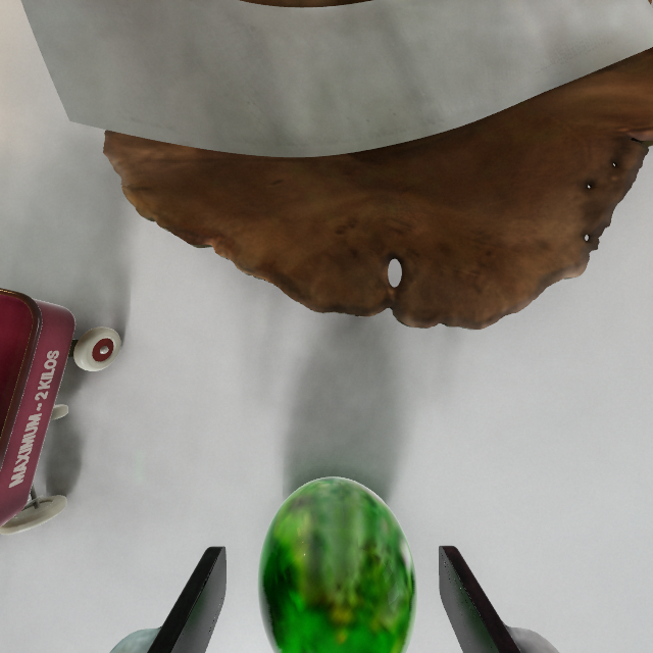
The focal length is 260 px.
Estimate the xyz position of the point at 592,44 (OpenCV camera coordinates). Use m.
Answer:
(0.116, -0.123, 0.111)

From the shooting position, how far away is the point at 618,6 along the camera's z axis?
0.111 metres

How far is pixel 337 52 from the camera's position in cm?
12.2

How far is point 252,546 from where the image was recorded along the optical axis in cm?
13.4

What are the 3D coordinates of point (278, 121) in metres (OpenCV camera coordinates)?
(-0.021, -0.088, 0.109)

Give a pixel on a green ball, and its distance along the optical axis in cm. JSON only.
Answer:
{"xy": [327, 534], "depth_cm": 9.3}

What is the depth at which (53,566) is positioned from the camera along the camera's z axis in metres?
0.133

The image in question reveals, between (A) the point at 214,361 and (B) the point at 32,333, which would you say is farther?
(A) the point at 214,361

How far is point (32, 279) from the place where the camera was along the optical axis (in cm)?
13.8

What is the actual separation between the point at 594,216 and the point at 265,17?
162 mm

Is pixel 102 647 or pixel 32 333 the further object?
pixel 102 647

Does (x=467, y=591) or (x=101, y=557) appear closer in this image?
(x=467, y=591)

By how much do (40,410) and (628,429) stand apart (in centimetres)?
28.0

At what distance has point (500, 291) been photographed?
0.280ft

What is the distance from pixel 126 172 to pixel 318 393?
0.118 m

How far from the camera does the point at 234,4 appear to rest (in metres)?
0.114

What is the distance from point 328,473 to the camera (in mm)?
135

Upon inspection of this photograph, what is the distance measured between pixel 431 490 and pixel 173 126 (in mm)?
195

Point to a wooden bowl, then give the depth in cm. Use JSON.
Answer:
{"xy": [484, 186], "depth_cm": 10.1}
